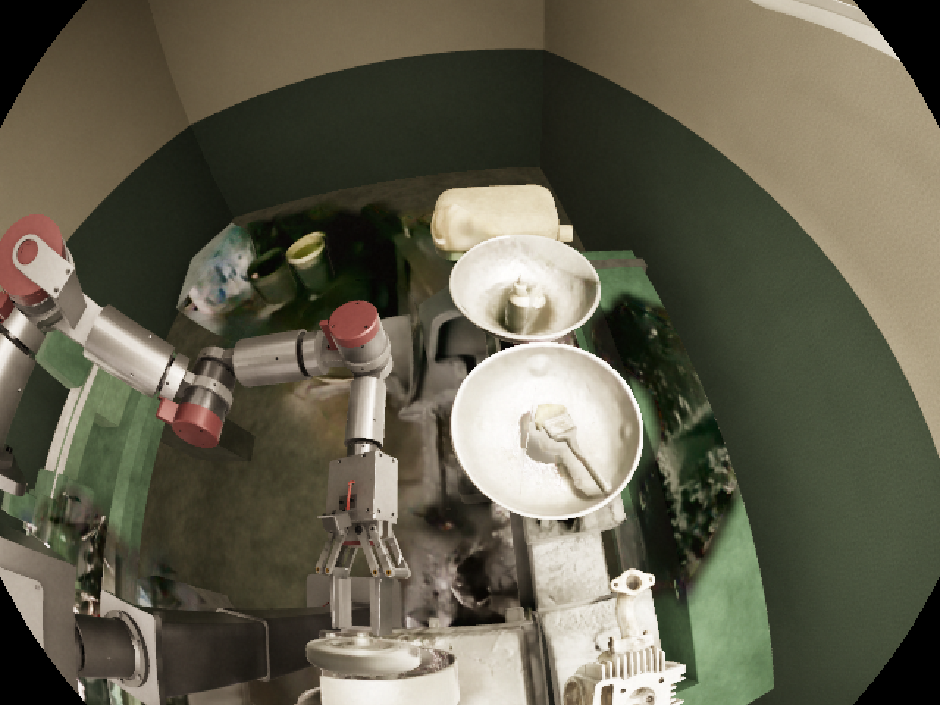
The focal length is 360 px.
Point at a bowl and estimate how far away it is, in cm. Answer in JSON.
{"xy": [486, 290], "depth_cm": 83.4}
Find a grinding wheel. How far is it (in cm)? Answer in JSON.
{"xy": [381, 655], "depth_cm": 24.8}
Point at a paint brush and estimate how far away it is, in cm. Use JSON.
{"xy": [564, 432], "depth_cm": 59.2}
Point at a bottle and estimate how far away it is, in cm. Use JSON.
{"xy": [522, 300], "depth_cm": 69.5}
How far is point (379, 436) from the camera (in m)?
0.43
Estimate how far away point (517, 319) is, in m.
0.74
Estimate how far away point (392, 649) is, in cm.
27.1
